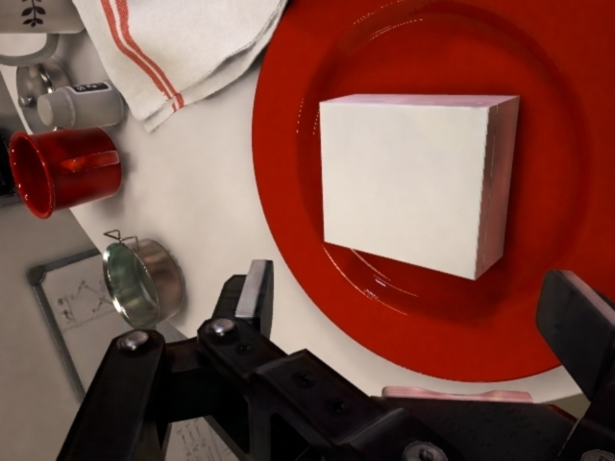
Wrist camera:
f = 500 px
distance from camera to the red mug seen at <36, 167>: 54.1 centimetres
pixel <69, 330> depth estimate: 124.4 centimetres
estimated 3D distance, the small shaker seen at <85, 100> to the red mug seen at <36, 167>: 12.3 centimetres
